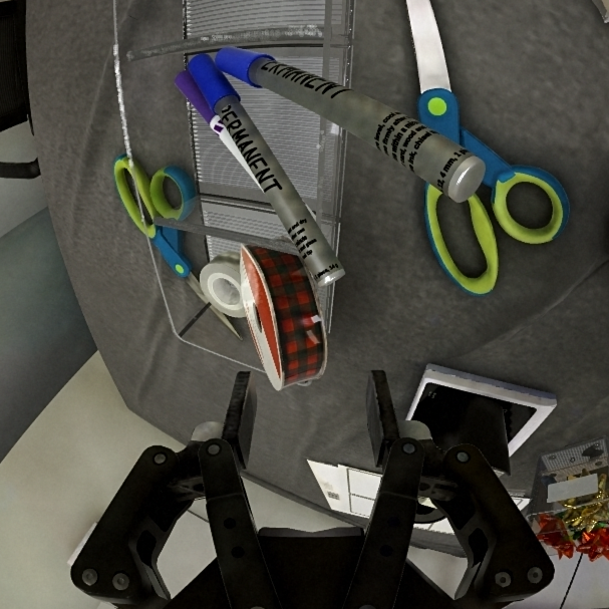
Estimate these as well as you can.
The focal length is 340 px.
Q1. Between the plaid ribbon spool near column 293, row 293 and the clear box near column 575, row 521, what's the distance? Roughly is fine.
A1. Roughly 30 cm in a straight line.

Q2. How far off is pixel column 479, row 9 from whoever took this picture? Roughly is fine.
A2. 11 cm, roughly.

Q3. How far is pixel column 498, row 185 from me, looking through this camera? Roughly is fine.
A3. It's 15 cm away.

Q4. please estimate depth for the permanent marker near column 258, row 151
Roughly is fine.
A4. 15 cm, roughly.

Q5. The red bow near column 595, row 548 from pixel column 519, row 122, distance? Roughly is fine.
A5. Looks like 37 cm.

